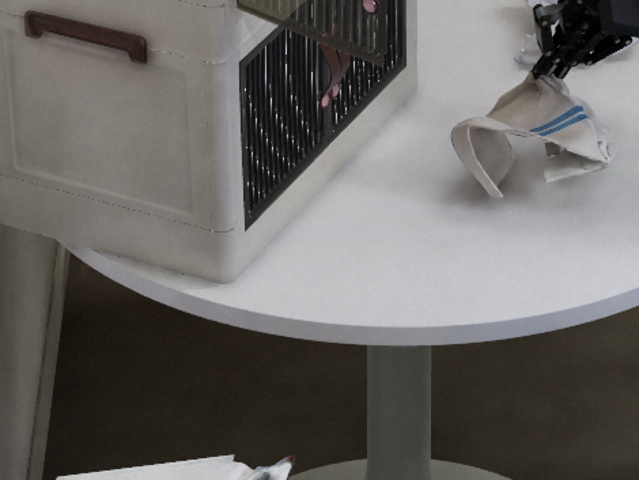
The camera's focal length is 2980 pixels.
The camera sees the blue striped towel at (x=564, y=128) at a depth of 3.22m.
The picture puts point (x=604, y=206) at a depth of 3.27m.
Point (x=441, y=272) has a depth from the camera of 3.16m.
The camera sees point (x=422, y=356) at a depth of 3.63m.
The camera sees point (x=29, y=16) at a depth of 3.08m.
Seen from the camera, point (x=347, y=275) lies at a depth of 3.16m.
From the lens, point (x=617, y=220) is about 3.25m away.
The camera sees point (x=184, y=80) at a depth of 3.03m.
